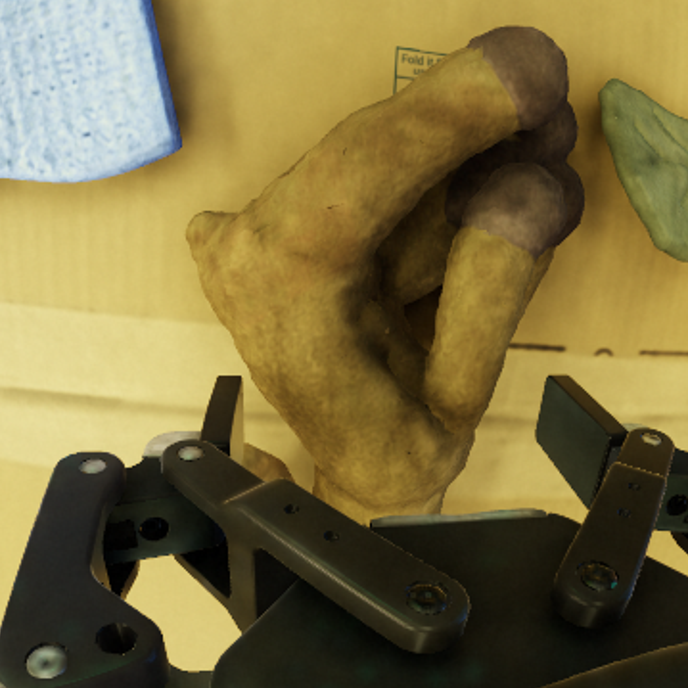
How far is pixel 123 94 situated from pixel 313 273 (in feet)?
0.25

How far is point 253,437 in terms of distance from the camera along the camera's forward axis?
21.6 centimetres

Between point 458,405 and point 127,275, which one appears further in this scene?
point 127,275

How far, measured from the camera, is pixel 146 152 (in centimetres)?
15.8

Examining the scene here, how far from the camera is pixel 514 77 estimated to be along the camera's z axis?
5.20 inches

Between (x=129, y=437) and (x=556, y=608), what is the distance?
0.17 m

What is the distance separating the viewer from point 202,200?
7.30 inches

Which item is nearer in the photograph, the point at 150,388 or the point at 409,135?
the point at 409,135

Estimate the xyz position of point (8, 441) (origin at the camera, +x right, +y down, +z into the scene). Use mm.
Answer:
(-132, 41, 207)

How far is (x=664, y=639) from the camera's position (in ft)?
0.23

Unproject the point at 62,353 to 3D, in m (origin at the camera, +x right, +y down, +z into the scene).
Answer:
(-0.102, 0.005, 0.198)

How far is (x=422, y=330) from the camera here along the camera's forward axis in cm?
20.9

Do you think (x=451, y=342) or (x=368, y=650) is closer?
(x=368, y=650)

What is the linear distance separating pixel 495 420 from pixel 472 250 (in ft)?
0.31

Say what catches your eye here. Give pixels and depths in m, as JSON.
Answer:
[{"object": "brown plush animal", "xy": [382, 234], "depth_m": 0.152}]

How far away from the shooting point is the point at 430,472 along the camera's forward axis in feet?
0.52

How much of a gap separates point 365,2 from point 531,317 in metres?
0.12

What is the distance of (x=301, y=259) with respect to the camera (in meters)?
0.15
